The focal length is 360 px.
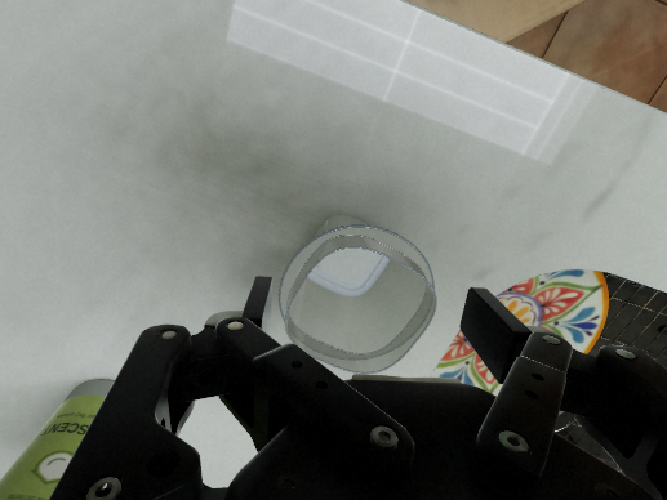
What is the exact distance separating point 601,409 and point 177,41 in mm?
224

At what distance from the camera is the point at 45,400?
0.256 metres

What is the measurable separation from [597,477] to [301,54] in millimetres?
188

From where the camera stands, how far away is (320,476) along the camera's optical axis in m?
0.067

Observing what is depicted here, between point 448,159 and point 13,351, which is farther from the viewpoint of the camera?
point 13,351

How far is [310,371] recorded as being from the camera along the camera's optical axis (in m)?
0.085

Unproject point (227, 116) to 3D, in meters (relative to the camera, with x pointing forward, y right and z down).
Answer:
(0.188, -0.056, -0.069)

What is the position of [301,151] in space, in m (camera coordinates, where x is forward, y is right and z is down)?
(0.197, -0.018, -0.053)

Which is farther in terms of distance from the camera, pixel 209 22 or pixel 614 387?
pixel 209 22

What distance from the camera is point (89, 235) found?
20.8cm

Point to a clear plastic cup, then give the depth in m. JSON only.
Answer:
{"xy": [348, 322], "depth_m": 0.210}

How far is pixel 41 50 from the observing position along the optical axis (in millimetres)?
170

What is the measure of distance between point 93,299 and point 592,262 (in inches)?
12.47

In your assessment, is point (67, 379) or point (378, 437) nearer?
point (378, 437)

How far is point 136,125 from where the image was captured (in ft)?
0.611

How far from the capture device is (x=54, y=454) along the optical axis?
0.194m

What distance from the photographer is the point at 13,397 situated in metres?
0.254

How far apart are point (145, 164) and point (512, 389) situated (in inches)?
7.78
